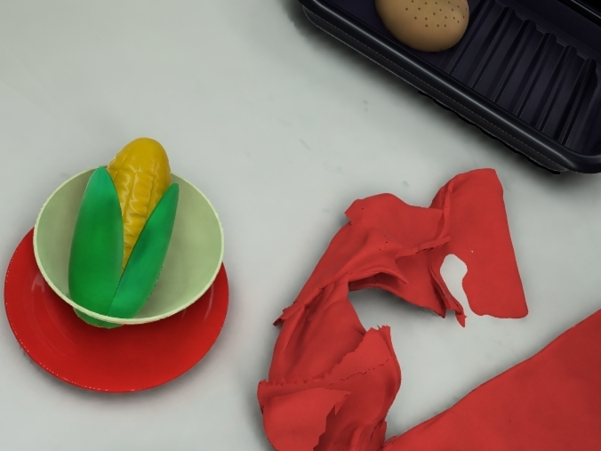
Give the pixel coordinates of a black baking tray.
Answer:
[535,91]

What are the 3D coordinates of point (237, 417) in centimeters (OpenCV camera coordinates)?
(-2.9, 8.9, 37.2)

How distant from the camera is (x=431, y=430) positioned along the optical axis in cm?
38.3

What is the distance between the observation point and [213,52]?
475 millimetres

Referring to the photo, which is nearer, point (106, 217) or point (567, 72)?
point (106, 217)

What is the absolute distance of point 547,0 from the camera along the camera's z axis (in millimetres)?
549

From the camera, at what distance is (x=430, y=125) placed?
493 millimetres

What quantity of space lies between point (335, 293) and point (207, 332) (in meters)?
0.063

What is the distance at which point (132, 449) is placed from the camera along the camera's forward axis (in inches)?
13.90

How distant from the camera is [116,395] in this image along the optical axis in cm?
36.3

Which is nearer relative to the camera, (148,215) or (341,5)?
(148,215)

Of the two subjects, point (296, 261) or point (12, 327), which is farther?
point (296, 261)

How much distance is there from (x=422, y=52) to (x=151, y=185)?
9.55 inches

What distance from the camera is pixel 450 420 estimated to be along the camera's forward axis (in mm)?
389

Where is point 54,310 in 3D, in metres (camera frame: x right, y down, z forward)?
(-0.112, 0.039, 0.371)

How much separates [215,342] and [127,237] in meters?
0.075

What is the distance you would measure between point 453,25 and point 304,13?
9.8 cm

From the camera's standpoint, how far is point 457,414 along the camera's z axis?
1.288 feet
